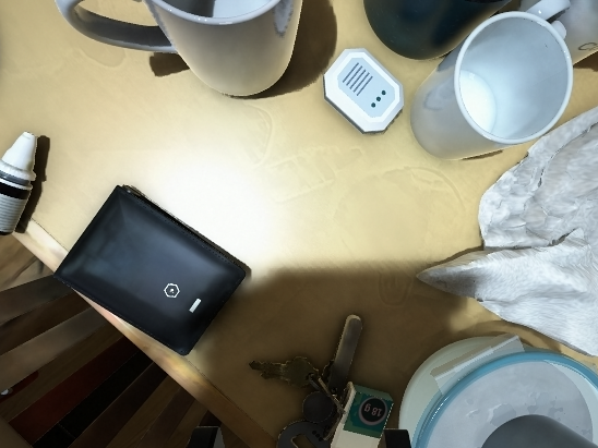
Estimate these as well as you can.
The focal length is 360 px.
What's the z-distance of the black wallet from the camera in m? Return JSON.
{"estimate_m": 0.276}
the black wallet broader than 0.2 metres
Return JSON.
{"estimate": false}
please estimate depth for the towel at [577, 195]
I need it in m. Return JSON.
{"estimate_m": 0.282}
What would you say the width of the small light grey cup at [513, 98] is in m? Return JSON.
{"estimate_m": 0.073}
